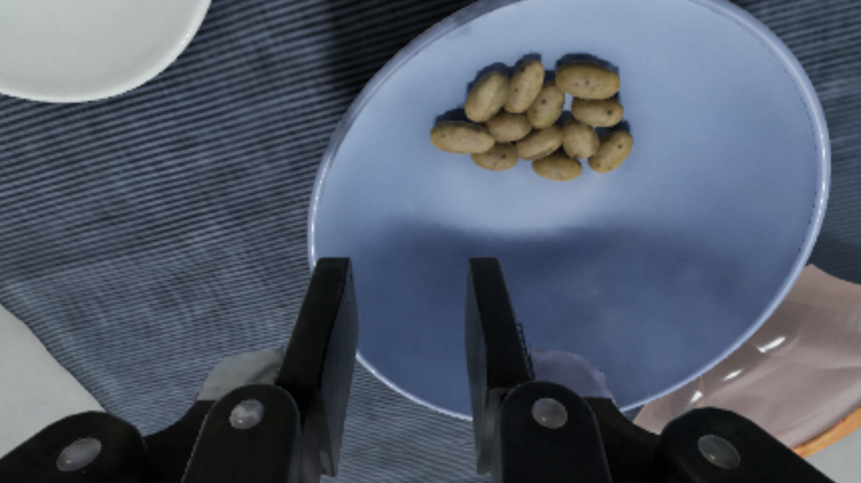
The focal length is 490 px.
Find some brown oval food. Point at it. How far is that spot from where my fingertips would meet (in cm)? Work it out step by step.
Where the fingertips would meet: pixel (410, 289), depth ≈ 10.7 cm
Brown oval food: pixel (487, 103), depth ≈ 17.8 cm
Ahead = object depth - fingertip depth = 17.8 - 10.7 = 7.1 cm
Right of the fingertips ≈ 2.6 cm
Down from the fingertips ≈ -6.0 cm
Straight-line distance = sqrt(ahead^2 + right^2 + down^2) = sqrt(7.1^2 + 2.6^2 + (-6.0)^2) = 9.7 cm
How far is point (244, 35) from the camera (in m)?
0.182
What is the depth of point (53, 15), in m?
0.172
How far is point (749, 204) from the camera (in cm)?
16.5
